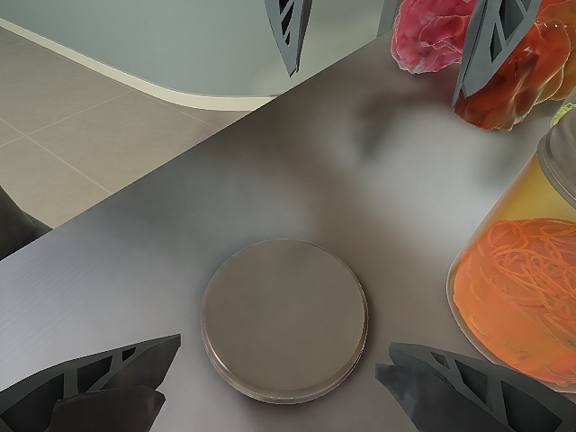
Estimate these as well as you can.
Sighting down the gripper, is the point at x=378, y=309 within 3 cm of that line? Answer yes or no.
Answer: no
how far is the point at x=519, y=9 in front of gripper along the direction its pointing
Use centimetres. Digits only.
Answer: 3.5
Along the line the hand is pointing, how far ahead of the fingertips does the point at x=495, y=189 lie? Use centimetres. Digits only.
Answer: 12.8
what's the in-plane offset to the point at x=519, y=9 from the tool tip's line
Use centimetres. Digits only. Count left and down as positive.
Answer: (-10.6, -14.2)
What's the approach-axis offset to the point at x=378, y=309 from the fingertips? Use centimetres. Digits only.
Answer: 5.4
